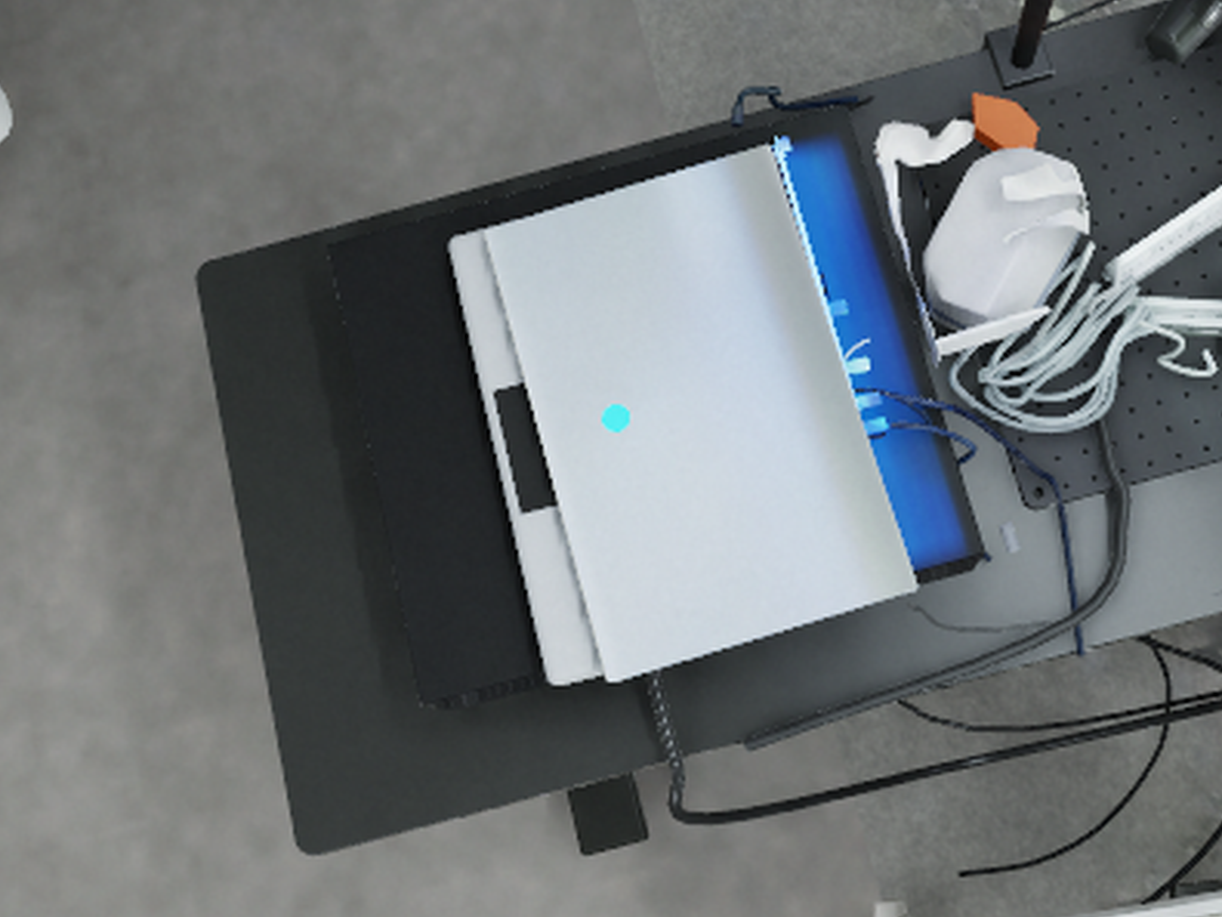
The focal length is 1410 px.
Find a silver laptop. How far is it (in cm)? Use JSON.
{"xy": [748, 421], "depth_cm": 114.2}
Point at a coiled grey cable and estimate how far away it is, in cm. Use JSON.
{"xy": [1109, 372], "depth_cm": 123.7}
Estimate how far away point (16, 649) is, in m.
2.05
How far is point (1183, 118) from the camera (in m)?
1.31
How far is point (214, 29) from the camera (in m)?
2.27
